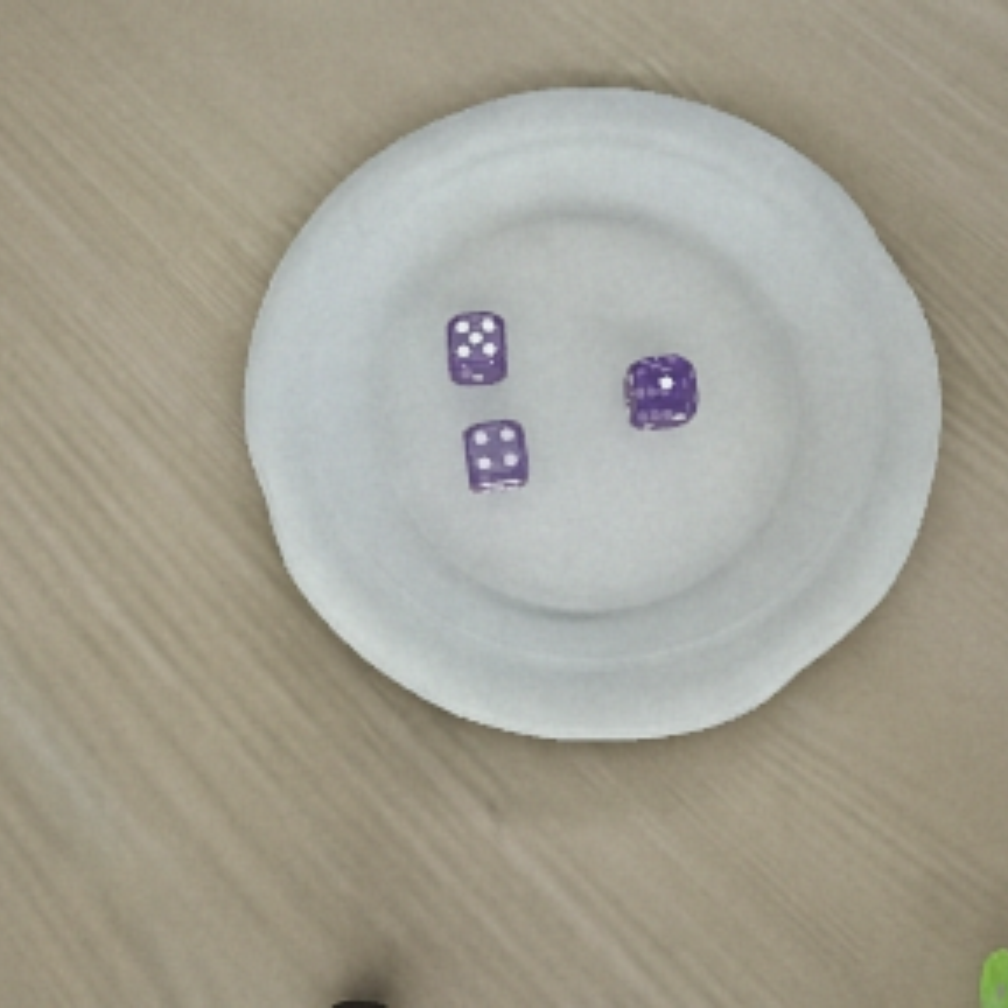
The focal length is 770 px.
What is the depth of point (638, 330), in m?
0.19
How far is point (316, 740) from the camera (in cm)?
17.8
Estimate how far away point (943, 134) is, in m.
0.20
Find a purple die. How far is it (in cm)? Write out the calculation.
Pixel: (484, 348)
Endpoints: (476, 312), (476, 384)
Apparent size = 384 - 312 = 72 px
Physical size ≈ 1.7 cm
Depth = focal length · physical size / apparent size = 770 · 1.7 / 72 = 18.2 cm
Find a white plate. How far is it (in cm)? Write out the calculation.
Pixel: (351, 481)
Endpoints: (245, 413), (940, 413)
Apparent size = 940 - 245 = 695 px
Physical size ≈ 15.6 cm
Depth = focal length · physical size / apparent size = 770 · 15.6 / 695 = 17.3 cm
